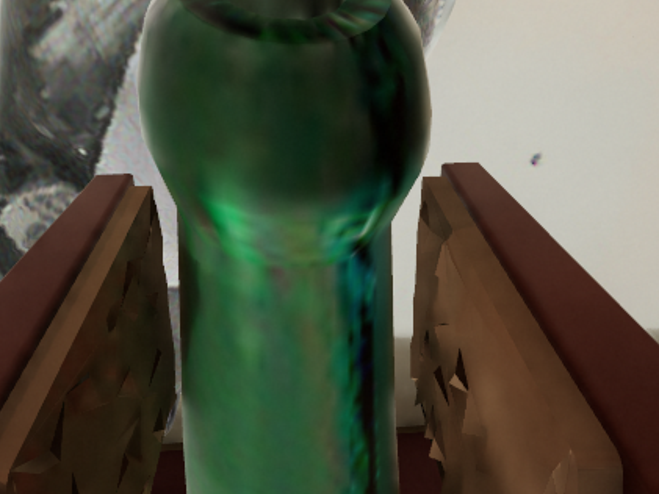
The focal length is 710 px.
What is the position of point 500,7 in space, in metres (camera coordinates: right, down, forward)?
(0.071, -0.100, 0.302)

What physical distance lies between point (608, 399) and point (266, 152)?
0.074 ft

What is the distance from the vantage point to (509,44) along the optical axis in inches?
12.33

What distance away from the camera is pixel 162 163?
48 mm

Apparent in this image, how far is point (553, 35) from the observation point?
12.47 inches

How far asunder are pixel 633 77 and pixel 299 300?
0.333 metres

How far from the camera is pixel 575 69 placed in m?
0.330

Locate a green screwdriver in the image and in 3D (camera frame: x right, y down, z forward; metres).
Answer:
(298, 41), at (-0.002, -0.012, 0.041)

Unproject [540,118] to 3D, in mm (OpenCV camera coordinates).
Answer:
(98, -60, 339)

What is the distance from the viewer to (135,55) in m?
0.183

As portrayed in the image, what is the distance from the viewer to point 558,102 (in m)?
0.337

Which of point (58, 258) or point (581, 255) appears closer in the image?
point (58, 258)

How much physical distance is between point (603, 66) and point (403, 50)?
321 millimetres

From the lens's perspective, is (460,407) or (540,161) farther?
(540,161)

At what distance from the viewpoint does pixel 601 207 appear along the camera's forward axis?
0.381 meters

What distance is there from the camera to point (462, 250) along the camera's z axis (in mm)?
51

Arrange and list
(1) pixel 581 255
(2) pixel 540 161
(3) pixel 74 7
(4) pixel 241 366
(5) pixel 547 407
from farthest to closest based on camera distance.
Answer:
1. (1) pixel 581 255
2. (2) pixel 540 161
3. (3) pixel 74 7
4. (4) pixel 241 366
5. (5) pixel 547 407

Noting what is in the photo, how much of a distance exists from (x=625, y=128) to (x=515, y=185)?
0.059m
